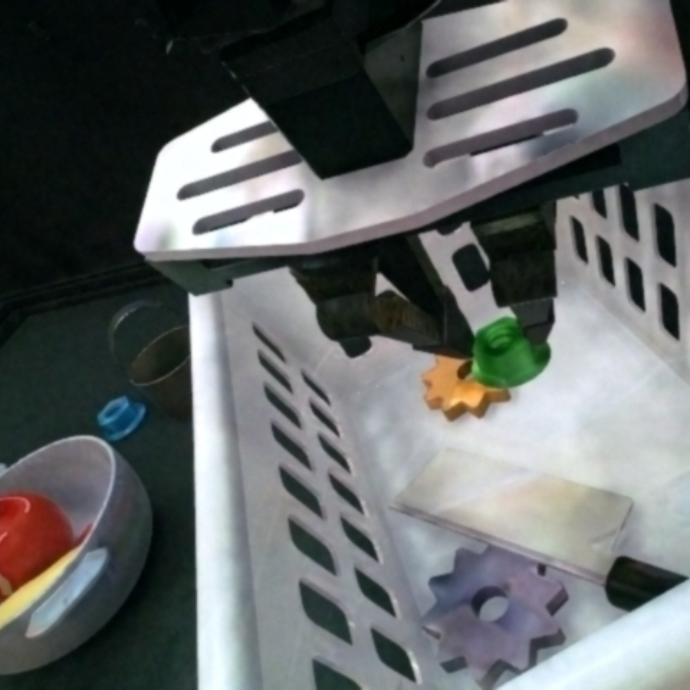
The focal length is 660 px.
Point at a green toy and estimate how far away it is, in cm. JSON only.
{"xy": [511, 351], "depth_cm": 25.1}
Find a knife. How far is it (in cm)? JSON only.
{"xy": [460, 480], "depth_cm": 28.8}
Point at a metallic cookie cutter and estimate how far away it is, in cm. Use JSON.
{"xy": [163, 370], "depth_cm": 46.4}
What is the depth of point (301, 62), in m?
0.135
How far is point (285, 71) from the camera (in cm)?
13.7
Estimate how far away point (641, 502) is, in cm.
25.2
